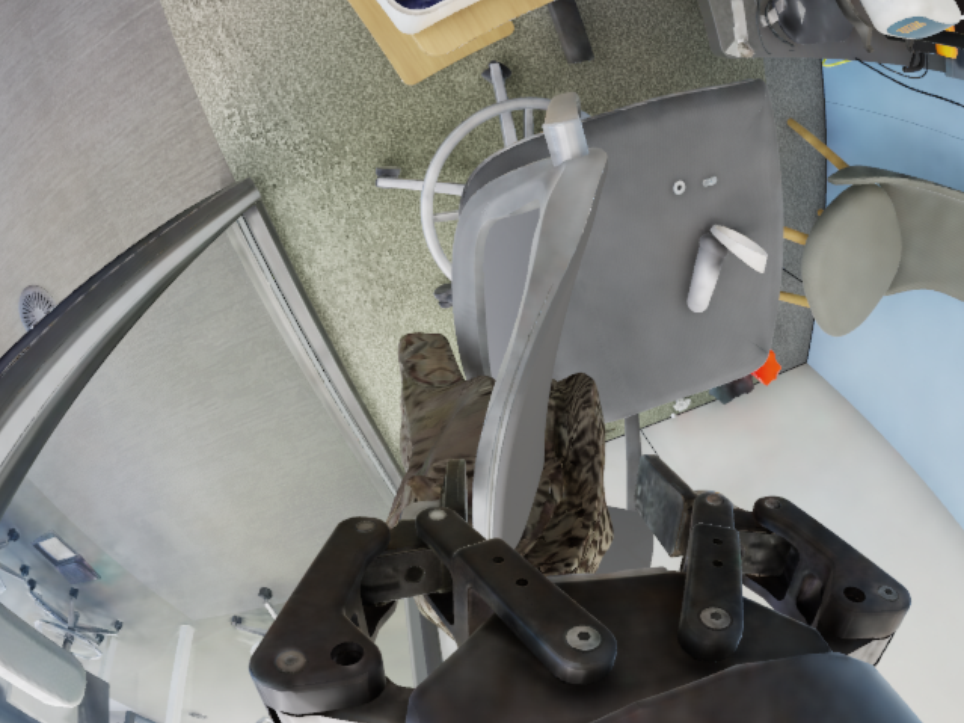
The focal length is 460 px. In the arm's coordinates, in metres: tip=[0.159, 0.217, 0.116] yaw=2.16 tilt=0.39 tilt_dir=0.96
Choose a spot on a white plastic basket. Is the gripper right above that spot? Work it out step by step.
White plastic basket: at (411, 18)
Spot straight below the gripper: (530, 422)
Gap right in the image ~ -0.027 m
Gap up in the image ~ 0.212 m
Image right, in the arm's axes = (cos(yaw), sin(yaw)) = (cos(2.16), sin(2.16)) = (-0.556, 0.831)
Image up, in the arm's axes = (-sin(yaw), cos(yaw)) = (-0.831, -0.556)
Move = gap right * image right + gap up * image up = -0.027 * (-0.556, 0.831) + 0.212 * (-0.831, -0.556) = (-0.161, -0.140) m
Target = tip + move = (0.159, 0.217) + (-0.161, -0.140) = (-0.002, 0.077) m
Length of the move = sqrt((-0.161)**2 + (-0.140)**2) = 0.213 m
Lined up (within 0.02 m)? 0.213 >= 0.02, so no
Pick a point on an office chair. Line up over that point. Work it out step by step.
Office chair: at (522, 272)
Spot straight below the gripper: (530, 422)
Gap right in the image ~ 0.049 m
Gap up in the image ~ -0.008 m (measured in the arm's xy plane; from this camera angle, the point appears above the landing spot)
Image right, in the arm's axes = (cos(yaw), sin(yaw)) = (cos(2.16), sin(2.16)) = (-0.556, 0.831)
Image up, in the arm's axes = (-sin(yaw), cos(yaw)) = (-0.831, -0.556)
Move = gap right * image right + gap up * image up = 0.049 * (-0.556, 0.831) + (-0.008) * (-0.831, -0.556) = (-0.021, 0.045) m
Target = tip + move = (0.159, 0.217) + (-0.021, 0.045) = (0.138, 0.262) m
Length of the move = sqrt((-0.021)**2 + 0.045**2) = 0.050 m
Lined up already (within 0.02 m)? 0.050 >= 0.02, so no
